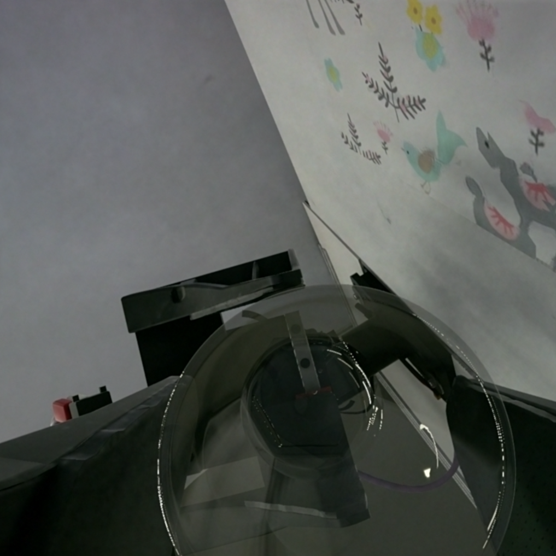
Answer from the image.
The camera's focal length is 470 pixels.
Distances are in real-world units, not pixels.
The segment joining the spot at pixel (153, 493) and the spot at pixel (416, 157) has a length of 29.3 cm.
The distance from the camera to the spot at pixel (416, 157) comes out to 32.1 cm.
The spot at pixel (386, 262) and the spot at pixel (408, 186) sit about 17.6 cm from each other.
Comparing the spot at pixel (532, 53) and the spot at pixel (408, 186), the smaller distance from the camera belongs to the spot at pixel (532, 53).
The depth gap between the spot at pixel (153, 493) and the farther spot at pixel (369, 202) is 39.0 cm.
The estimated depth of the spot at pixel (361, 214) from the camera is 51.8 cm.
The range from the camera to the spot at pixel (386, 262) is 53.0 cm.
